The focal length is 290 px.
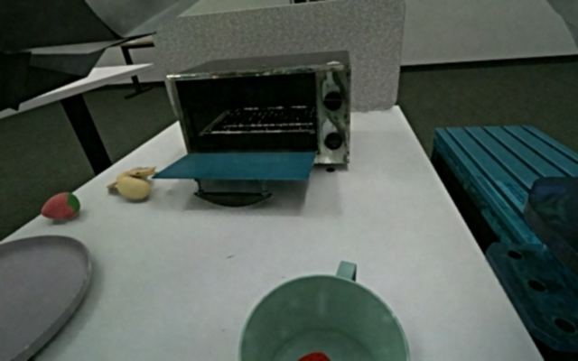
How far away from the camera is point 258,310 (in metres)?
0.251

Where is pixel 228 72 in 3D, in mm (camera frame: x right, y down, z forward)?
(-118, -212, 571)

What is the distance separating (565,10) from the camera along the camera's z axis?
0.166 metres

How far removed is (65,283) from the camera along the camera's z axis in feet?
1.303

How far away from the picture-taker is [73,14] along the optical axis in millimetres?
85

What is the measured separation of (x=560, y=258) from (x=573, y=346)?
7.8cm

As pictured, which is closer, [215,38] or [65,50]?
[65,50]

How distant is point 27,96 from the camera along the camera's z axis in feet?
0.348

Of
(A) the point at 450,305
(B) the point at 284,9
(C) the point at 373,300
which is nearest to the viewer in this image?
(C) the point at 373,300

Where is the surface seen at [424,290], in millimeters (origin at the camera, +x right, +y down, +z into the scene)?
(160, 130, 344)

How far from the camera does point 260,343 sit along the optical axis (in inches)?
10.22

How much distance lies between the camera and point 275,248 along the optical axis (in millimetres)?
427

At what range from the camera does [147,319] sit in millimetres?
341

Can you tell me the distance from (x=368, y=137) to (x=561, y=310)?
1.731ft

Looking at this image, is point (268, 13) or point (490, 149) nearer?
point (490, 149)

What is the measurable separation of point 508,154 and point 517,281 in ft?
1.273

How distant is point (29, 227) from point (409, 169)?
0.731 meters
